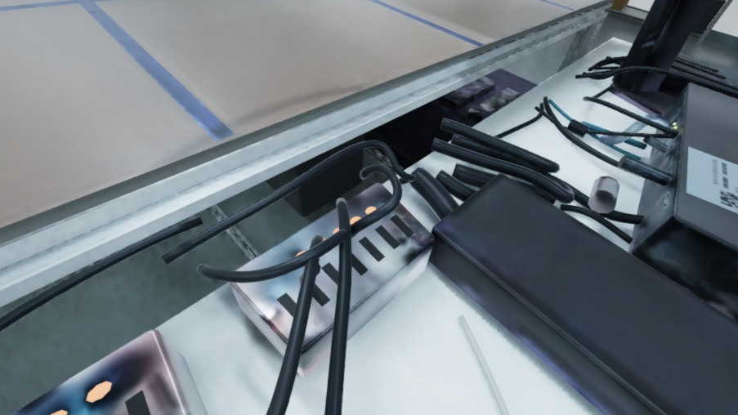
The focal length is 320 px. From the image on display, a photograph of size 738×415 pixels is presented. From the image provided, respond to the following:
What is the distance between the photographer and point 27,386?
2.450ft

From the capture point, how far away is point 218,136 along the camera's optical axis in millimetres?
172

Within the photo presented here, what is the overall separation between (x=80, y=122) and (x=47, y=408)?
0.405 ft

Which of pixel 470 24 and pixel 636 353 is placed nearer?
pixel 636 353

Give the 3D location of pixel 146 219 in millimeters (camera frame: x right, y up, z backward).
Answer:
(-111, -5, -179)

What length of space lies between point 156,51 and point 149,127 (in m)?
0.093

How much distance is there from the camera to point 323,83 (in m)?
0.216

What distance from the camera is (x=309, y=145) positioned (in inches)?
9.09

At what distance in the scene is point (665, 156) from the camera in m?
0.268

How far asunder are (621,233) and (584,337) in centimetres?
13.1

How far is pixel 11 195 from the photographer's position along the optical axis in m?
0.141

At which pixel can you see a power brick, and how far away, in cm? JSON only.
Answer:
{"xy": [619, 325], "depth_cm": 16.2}

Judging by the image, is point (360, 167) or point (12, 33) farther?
point (360, 167)

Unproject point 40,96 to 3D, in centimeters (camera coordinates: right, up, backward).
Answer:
(-17.1, 6.0, -18.7)

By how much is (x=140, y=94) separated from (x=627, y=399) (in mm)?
297

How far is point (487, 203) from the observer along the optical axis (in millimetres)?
216

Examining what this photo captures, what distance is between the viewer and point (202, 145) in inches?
6.56
